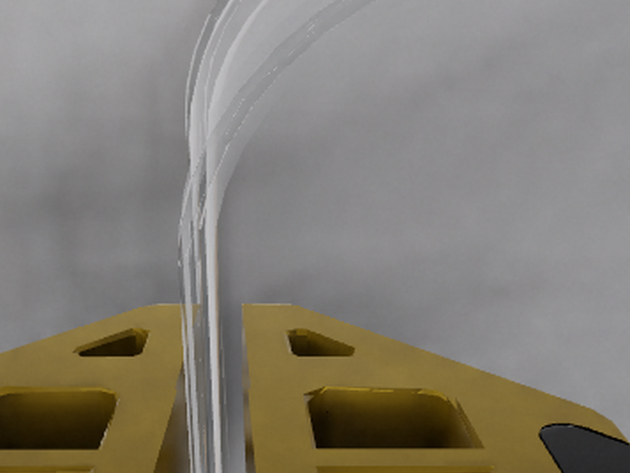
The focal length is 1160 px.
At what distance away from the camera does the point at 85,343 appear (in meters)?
0.094

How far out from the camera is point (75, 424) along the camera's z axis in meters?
0.087

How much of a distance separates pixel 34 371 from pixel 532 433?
0.037 m

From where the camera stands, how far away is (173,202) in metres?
0.125

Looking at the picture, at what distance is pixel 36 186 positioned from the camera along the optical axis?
121mm

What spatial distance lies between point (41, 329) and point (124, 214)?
0.064ft

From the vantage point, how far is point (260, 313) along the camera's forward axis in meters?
0.101

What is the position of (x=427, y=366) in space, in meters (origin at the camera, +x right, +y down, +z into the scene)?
(0.009, 0.010, 0.090)

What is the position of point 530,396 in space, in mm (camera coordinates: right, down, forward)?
(16, 12, 85)

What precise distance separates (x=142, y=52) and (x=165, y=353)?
35mm

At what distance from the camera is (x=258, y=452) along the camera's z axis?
75 millimetres

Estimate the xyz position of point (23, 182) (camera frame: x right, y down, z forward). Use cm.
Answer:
(-3.1, -0.6, 12.0)

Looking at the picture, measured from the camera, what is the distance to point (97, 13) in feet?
0.359

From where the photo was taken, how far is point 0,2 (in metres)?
0.107

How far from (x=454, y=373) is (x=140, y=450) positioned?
1.03 inches

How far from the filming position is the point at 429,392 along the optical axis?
0.086m

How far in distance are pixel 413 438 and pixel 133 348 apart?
0.083ft
